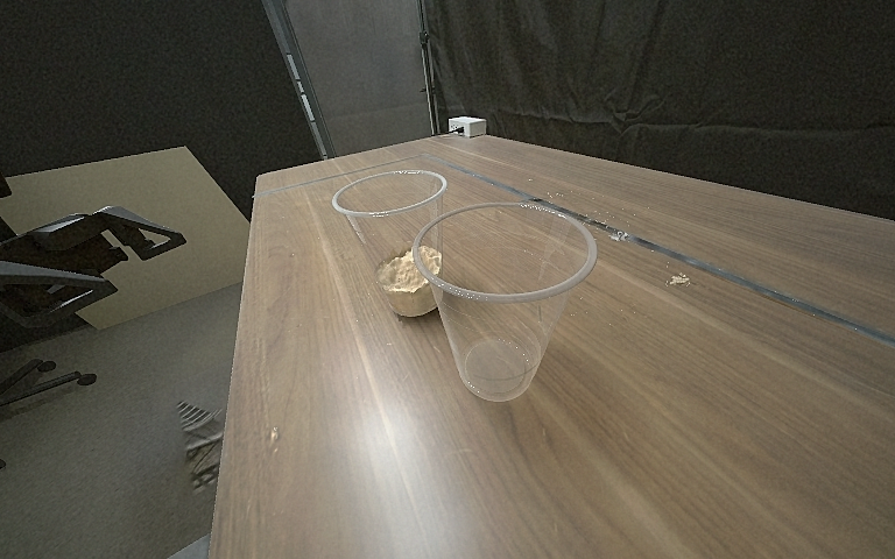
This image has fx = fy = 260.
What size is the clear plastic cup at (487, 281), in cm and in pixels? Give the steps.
Actual span ≈ 10.6 cm
Endpoints: (451, 349), (531, 203)
Apparent span = √((531 - 451)² + (349 - 203)²) = 166 px
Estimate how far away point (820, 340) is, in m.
0.21
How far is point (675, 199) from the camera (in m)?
0.41
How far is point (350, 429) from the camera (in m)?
0.19
